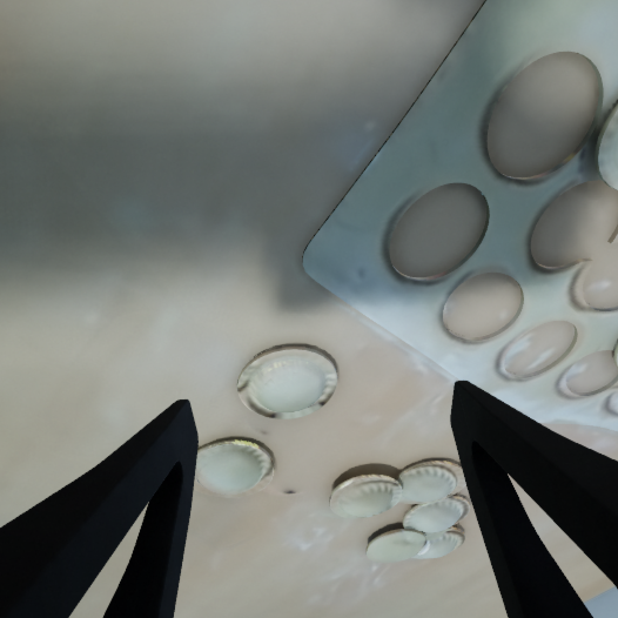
The camera sees the point at (505,395) at a depth of 10 inches.
From where the picture was taken, the point at (613,411) is about 11 inches away.
Between the point at (536,470) and the point at (583,338), the one more in the foreground is the point at (536,470).
